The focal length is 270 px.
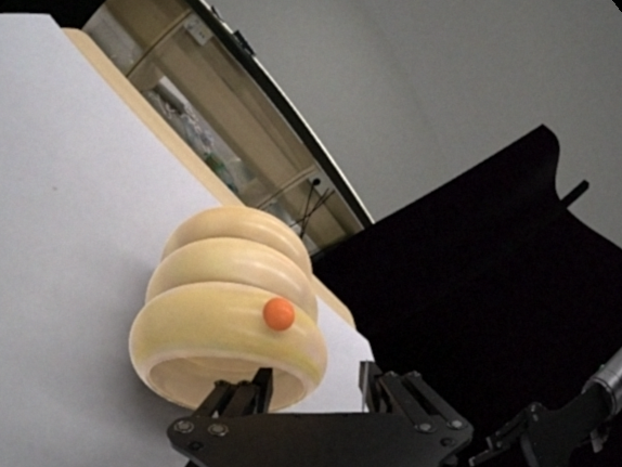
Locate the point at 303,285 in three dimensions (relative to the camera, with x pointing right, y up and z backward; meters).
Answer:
(-0.004, -0.026, -0.133)

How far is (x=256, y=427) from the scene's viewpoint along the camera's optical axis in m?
0.06

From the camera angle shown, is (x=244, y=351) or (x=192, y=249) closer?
(x=244, y=351)

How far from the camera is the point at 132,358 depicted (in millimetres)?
94

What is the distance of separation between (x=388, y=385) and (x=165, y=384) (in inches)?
4.98

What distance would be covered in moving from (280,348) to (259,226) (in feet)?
0.23

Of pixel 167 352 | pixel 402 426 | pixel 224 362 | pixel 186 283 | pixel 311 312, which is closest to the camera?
pixel 402 426

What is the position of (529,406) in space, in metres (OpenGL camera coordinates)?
(0.201, -0.156, -0.149)

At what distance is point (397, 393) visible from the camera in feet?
0.27

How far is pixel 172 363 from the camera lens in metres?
0.14

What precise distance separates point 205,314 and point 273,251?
0.05 meters

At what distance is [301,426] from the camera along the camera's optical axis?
0.07 m

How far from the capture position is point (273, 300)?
97 millimetres

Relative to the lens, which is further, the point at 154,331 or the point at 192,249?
the point at 192,249

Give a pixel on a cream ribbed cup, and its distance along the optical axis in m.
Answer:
[201,302], 0.091 m

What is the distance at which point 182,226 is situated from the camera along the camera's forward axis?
14.2 cm

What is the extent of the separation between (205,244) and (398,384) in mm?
106

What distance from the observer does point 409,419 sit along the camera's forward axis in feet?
0.21
